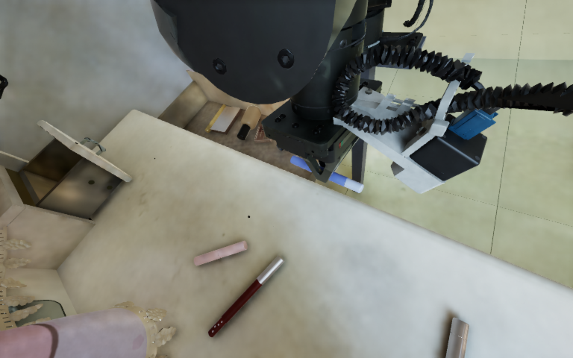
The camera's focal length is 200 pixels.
**Question:** Could you check if the spot at pixel (x=190, y=326) is closer to the camera than 0.6m? Reply YES or NO.
**Answer:** YES.

**Question:** Quick one: depth of the blue cosmetic pen seen at (x=339, y=180)?
**Answer:** It's roughly 0.23m from the lens.

**Question:** What is the distance between the camera and the pink cosmetic tube seen at (x=217, y=253)?
**Answer:** Around 0.29m.

**Question:** Which is the more distant of the flat rectangular box seen at (x=226, y=119) and the dark red cosmetic pen seen at (x=222, y=321)?
**Answer:** The more distant is the flat rectangular box.

**Question:** From this vantage point, how far off is the spot at pixel (x=105, y=138)?
**Answer:** It's 0.57m away.

**Question:** Of the beige foundation bottle seen at (x=249, y=115) and the small drawer seen at (x=66, y=189), which sits deeper in the scene?
**Answer:** The beige foundation bottle is further.

